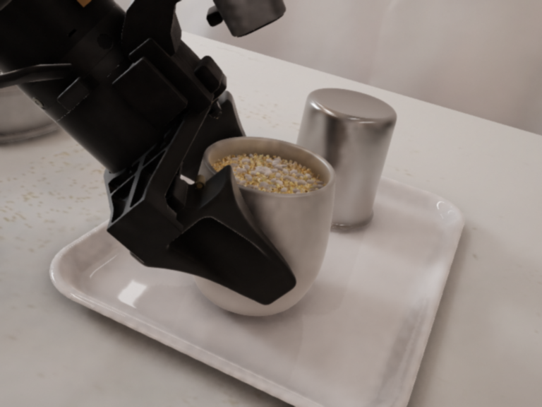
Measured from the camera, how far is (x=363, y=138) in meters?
0.374

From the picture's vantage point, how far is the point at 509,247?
43.4 centimetres

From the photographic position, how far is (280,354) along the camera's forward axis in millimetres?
288

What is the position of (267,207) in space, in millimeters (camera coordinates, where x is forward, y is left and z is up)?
(266, 1, -2)

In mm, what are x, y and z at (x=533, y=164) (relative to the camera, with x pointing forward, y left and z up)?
(598, -268, 39)

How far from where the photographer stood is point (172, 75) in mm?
246

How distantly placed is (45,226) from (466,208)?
324 mm

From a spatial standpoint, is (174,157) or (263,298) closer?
(174,157)

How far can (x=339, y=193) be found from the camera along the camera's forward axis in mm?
392

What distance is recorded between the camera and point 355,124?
369mm

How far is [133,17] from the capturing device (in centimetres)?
23.4

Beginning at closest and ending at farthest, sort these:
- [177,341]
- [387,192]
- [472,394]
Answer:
[177,341] < [472,394] < [387,192]

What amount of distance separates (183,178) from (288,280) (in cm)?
16.2

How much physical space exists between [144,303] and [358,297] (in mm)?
123

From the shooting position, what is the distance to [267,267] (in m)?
0.272

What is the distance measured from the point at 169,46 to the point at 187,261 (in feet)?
0.300

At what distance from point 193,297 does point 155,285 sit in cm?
2.2

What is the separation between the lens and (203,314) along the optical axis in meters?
0.304

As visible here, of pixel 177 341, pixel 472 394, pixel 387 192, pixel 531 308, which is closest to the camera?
pixel 177 341

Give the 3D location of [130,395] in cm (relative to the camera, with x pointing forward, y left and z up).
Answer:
(25.5, 6.1, -8.4)

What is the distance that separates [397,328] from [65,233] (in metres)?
0.202

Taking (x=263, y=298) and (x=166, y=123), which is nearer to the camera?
(x=166, y=123)
